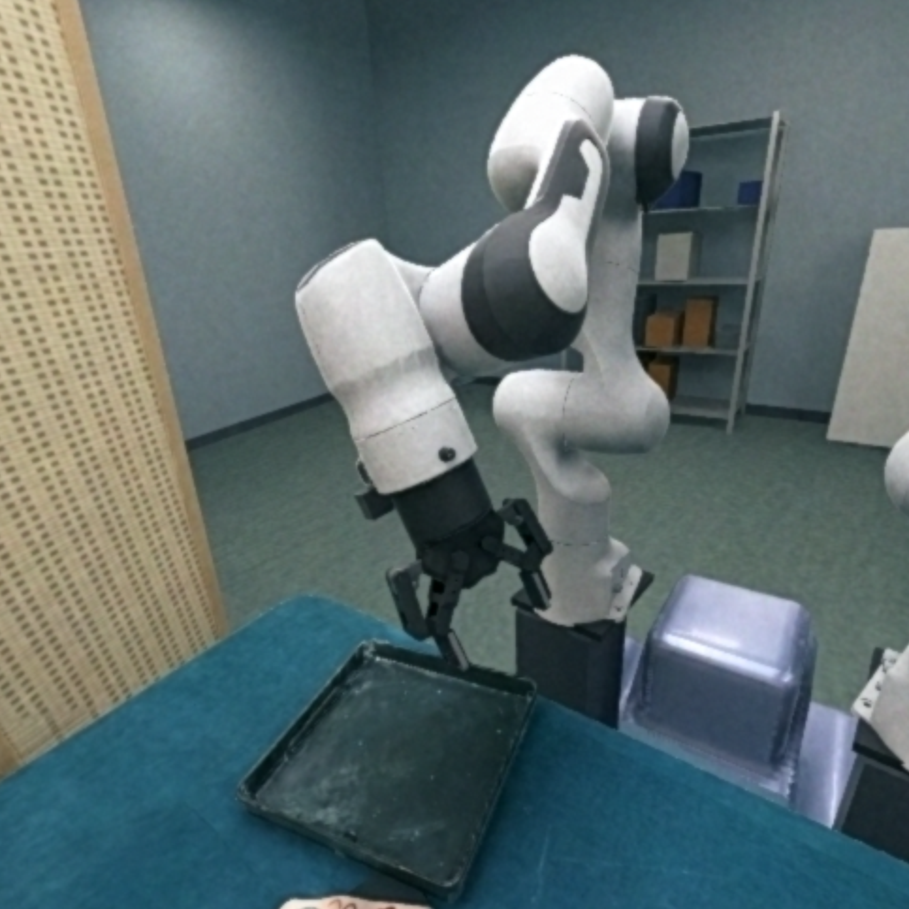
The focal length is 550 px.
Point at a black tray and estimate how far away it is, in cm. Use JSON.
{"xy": [411, 817], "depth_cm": 61.0}
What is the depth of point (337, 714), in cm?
74.7
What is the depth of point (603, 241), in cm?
72.8
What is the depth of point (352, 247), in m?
0.389
